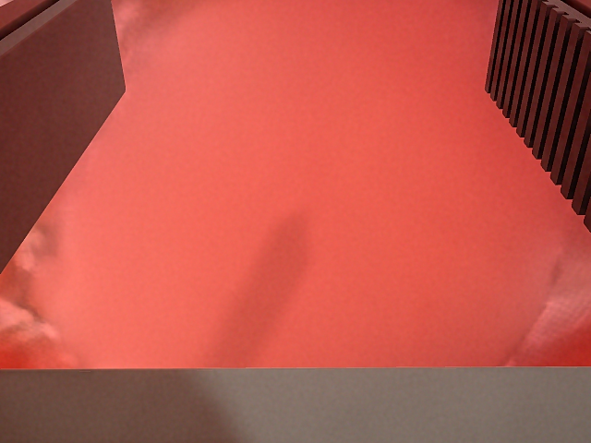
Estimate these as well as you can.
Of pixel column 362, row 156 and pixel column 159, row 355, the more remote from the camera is pixel column 159, row 355.
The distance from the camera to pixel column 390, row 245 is 20.2 cm.
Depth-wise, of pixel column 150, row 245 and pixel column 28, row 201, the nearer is pixel column 28, row 201.
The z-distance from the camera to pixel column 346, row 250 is 20.3 cm.
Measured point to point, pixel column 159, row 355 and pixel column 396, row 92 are 12.7 cm apart.
